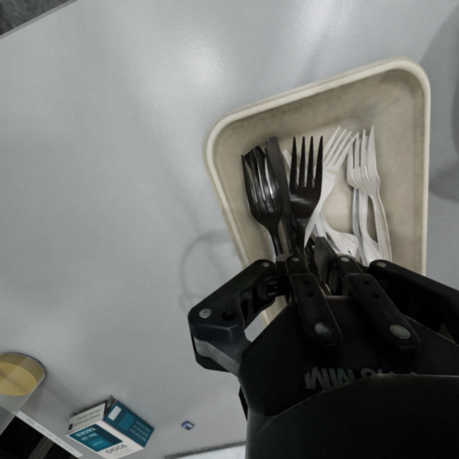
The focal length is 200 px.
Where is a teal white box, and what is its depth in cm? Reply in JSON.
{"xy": [132, 433], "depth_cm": 29.3}
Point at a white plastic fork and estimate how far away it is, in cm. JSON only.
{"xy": [328, 180], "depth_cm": 18.6}
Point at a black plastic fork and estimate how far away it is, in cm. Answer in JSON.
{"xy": [302, 204], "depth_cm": 18.2}
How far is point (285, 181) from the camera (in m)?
0.172
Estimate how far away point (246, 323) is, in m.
0.107
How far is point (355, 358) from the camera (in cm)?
6.6
